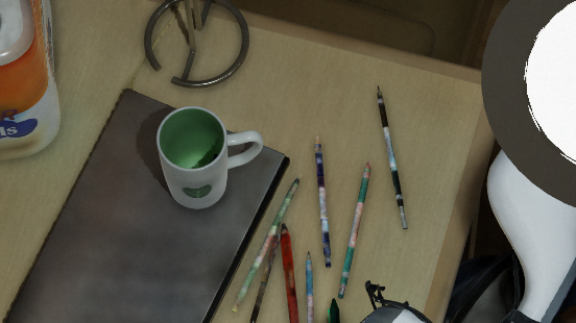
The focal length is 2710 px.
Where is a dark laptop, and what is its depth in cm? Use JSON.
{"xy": [118, 279], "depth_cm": 336.2}
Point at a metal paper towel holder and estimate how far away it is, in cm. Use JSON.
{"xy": [149, 28], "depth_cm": 349.3}
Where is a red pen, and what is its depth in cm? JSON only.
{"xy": [289, 290], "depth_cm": 337.2}
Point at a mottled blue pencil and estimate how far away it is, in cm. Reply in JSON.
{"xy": [309, 264], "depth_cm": 338.7}
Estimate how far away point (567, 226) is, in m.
2.81
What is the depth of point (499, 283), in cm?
335.4
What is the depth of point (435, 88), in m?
3.48
